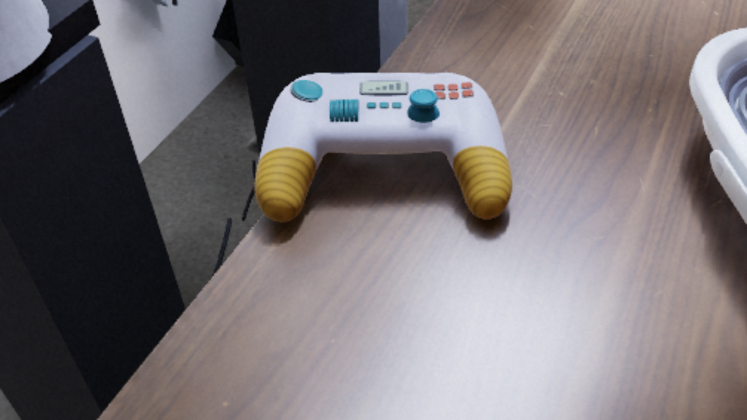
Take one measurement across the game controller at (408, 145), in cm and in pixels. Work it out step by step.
Physical span ≈ 15.0 cm
Opposite edges: (261, 148), (504, 144)
Span in the image = √((504 - 261)² + (148 - 144)²) = 243 px
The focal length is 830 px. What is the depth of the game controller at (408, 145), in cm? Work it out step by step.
Depth = focal length × physical span / span in the image = 830 × 15.0 / 243 = 51.2 cm
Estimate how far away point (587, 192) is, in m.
0.548
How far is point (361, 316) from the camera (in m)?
0.469
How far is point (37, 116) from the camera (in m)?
0.610
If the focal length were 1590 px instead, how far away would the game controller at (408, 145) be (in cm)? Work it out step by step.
Depth = focal length × physical span / span in the image = 1590 × 15.0 / 243 = 98.1 cm
